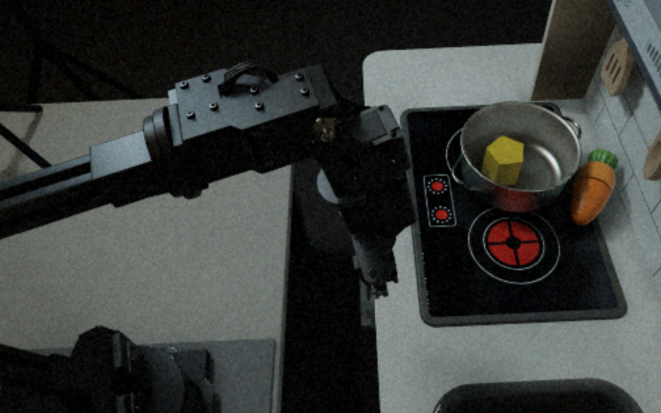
From the viewpoint of this photo, the yellow block at x=493, y=167 is 55.7 cm away.
The z-distance from the camera to the carrot at x=585, y=211 is 52.2 cm.
Between the wooden slotted spatula at x=618, y=66 and the pot at x=546, y=165, the greater distance from the camera belongs to the pot.
The image puts the point at x=478, y=312 at a depth of 50.2 cm.
A straight line from the yellow block at x=493, y=167 to the pot at x=546, y=165 would be 7.6 cm long.
Of the point at x=325, y=5 and the point at x=74, y=320, the shallower in depth is the point at x=74, y=320.
Going straight from the wooden slotted spatula at x=618, y=66 to the carrot at x=585, y=211 covers 14.6 cm.
From where the picture was taken, the point at x=280, y=248 is about 70.6 cm away.
